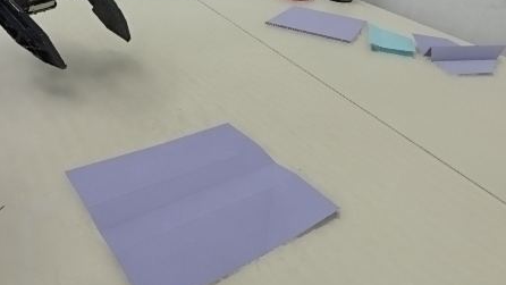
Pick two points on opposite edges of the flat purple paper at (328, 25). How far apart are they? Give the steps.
Actual size ≈ 14.6 cm
Opposite edges: (278, 14), (358, 32)
Size in the image = √((358 - 278)² + (32 - 14)²) = 82 px
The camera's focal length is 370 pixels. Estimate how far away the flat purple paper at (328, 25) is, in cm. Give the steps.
Depth = focal length · actual size / size in the image = 370 · 14.6 / 82 = 65.9 cm
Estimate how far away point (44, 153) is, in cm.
29.6
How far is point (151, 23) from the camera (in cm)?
57.6
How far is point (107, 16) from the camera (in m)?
0.404
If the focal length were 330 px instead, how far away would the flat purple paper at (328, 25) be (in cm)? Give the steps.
Depth = focal length · actual size / size in the image = 330 · 14.6 / 82 = 58.8 cm
